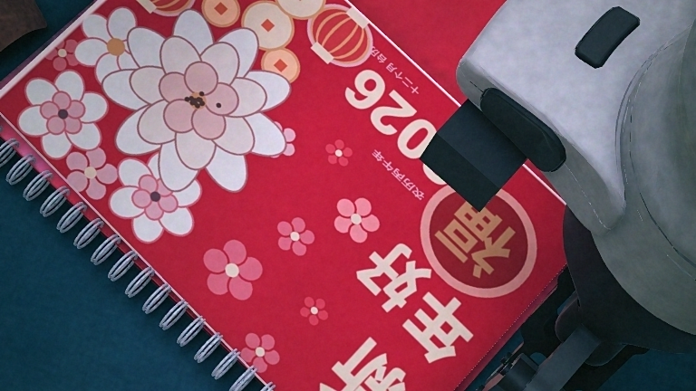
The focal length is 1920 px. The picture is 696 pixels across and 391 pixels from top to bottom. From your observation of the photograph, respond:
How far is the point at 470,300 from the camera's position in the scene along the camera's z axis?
74.6cm

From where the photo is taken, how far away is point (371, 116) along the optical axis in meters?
0.77

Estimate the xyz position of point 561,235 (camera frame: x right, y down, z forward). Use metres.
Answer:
(0.085, 0.016, 0.761)

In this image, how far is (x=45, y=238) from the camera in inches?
29.19

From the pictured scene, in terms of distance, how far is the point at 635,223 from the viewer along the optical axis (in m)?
0.53

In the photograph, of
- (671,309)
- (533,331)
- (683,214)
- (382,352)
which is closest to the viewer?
(683,214)

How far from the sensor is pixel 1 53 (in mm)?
764

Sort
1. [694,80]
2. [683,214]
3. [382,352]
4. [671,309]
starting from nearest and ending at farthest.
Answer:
[694,80] → [683,214] → [671,309] → [382,352]

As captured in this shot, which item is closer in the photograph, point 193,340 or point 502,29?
point 502,29

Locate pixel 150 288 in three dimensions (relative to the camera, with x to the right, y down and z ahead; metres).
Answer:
(-0.076, 0.036, 0.741)

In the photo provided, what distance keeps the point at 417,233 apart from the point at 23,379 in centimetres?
16.2

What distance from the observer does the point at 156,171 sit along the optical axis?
744mm

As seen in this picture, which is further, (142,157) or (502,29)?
(142,157)

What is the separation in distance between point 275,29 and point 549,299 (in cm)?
18.5

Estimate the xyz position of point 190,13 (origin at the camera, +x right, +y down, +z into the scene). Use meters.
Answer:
(-0.063, -0.073, 0.768)

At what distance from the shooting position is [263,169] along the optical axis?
751mm

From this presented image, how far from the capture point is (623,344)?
24.28 inches

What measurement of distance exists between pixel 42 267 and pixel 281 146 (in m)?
0.10

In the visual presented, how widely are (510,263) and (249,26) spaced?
0.464ft

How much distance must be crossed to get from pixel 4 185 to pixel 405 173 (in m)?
0.16

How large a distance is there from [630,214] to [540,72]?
49 mm

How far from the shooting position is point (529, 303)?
750 mm

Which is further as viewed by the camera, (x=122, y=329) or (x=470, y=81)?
(x=122, y=329)
